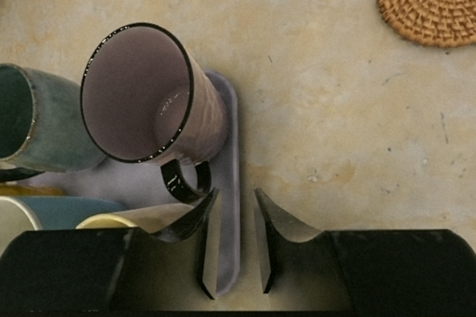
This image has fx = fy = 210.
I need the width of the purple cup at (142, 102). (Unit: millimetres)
78 millimetres
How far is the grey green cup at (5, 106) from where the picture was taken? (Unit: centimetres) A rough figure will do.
21 centimetres
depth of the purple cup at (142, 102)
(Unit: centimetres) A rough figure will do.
20 centimetres
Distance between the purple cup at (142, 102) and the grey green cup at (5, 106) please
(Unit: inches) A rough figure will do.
5 inches
